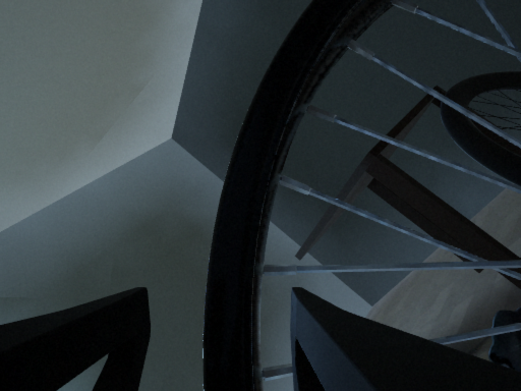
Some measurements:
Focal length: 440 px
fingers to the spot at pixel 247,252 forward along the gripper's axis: 21 mm
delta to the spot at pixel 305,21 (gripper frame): 27 mm to the right, then 77 mm up, then 71 mm forward
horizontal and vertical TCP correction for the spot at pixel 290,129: 22 mm to the right, then 40 mm up
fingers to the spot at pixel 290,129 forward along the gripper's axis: 55 mm
